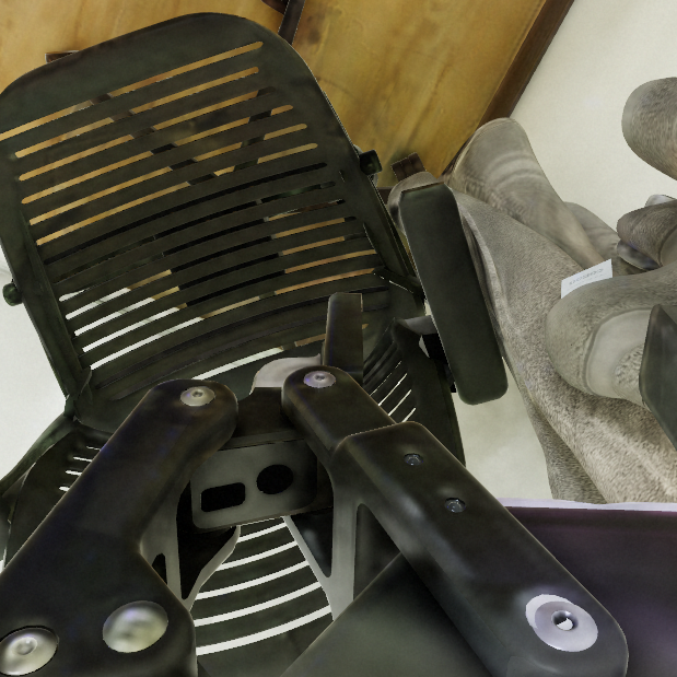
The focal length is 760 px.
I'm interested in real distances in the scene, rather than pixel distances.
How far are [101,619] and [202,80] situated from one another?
82.7cm

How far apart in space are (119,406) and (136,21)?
0.660 meters

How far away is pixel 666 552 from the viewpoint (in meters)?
0.090

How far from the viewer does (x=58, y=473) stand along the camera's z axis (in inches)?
33.20

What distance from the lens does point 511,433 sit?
0.858m

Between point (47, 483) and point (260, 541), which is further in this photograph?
point (47, 483)

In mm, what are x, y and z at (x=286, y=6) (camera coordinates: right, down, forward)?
(-85, -540, 1195)

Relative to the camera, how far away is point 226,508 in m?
0.119

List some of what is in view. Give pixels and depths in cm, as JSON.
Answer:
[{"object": "black chair", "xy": [460, 347], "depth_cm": 73.1}]

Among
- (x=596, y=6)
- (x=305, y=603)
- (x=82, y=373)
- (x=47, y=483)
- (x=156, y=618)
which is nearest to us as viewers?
(x=156, y=618)

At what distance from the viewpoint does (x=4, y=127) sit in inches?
33.18

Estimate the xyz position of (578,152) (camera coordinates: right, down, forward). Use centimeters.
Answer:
(30.9, -24.0, 95.5)

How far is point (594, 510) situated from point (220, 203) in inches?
34.04

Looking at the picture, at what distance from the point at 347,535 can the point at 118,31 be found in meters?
1.318

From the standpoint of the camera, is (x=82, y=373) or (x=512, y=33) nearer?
(x=82, y=373)

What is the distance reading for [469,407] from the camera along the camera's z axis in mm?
980

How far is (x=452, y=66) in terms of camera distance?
1299 millimetres

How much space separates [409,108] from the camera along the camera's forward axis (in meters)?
1.329
